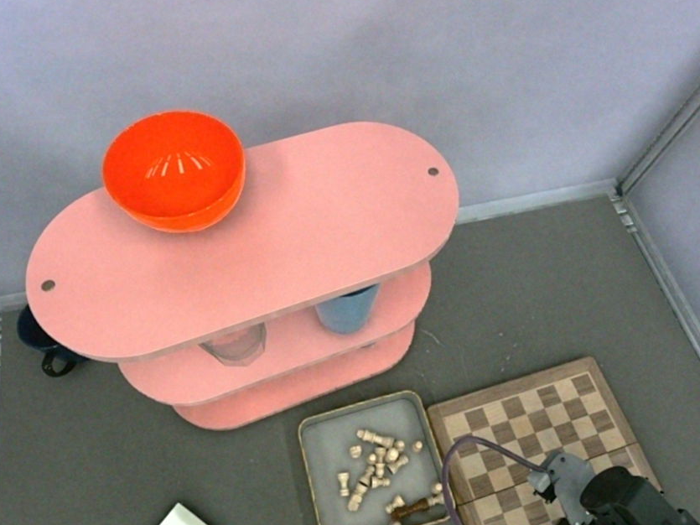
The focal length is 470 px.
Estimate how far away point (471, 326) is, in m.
0.807
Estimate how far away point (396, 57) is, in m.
0.571
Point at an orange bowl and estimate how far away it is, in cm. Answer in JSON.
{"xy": [184, 165], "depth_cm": 44.0}
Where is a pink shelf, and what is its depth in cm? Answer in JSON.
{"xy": [369, 202], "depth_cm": 45.7}
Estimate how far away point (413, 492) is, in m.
0.690
